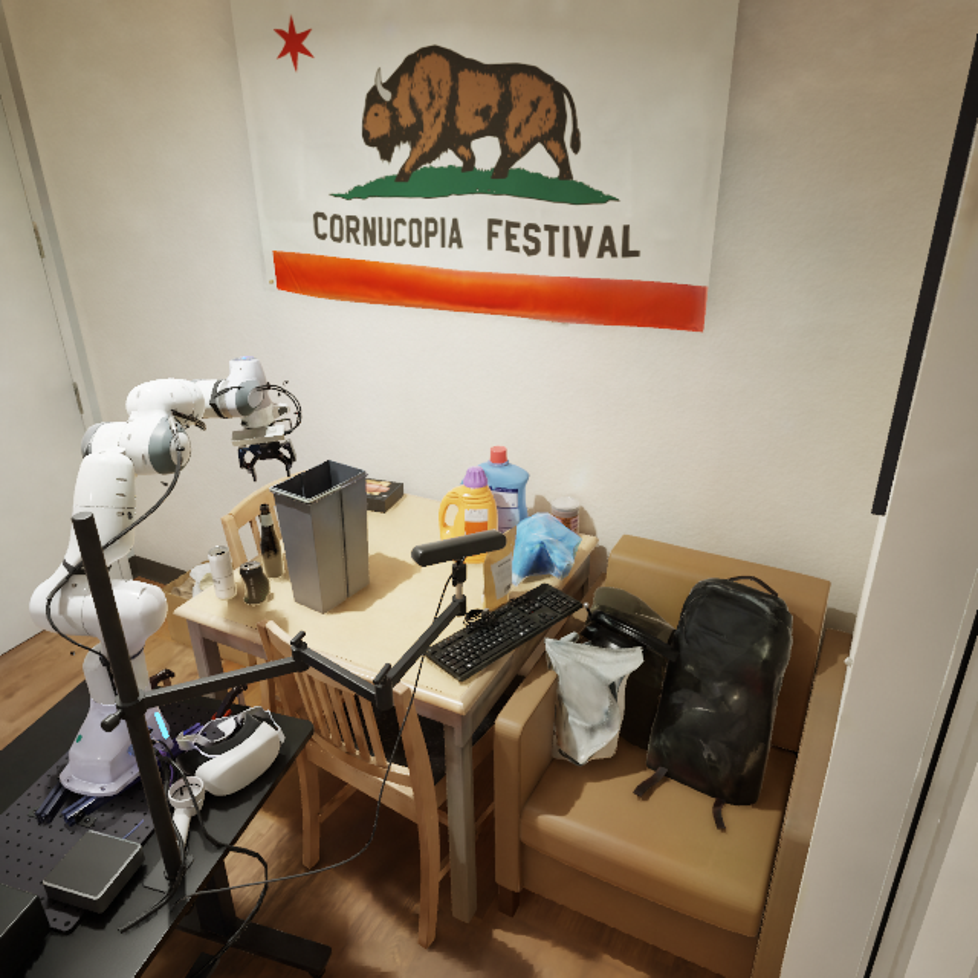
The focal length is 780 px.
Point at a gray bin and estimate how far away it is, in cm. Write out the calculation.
Position in the image: (318, 526)
Edge pixels: (314, 466), (345, 600)
Span in pixels = sqrt((345 - 314)**2 + (600 - 466)**2) = 138 px
Physical span ~ 38.0 cm
Depth = focal length * physical span / span in pixels = 780 * 38.0 / 138 = 214.8 cm
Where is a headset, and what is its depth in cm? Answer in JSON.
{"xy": [219, 770], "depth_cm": 152.6}
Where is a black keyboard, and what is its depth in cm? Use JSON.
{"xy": [472, 642], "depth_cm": 194.8}
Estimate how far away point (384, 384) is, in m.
2.67
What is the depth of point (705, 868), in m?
1.78
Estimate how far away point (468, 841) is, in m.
2.01
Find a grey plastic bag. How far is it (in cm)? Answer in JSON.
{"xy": [587, 722], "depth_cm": 201.1}
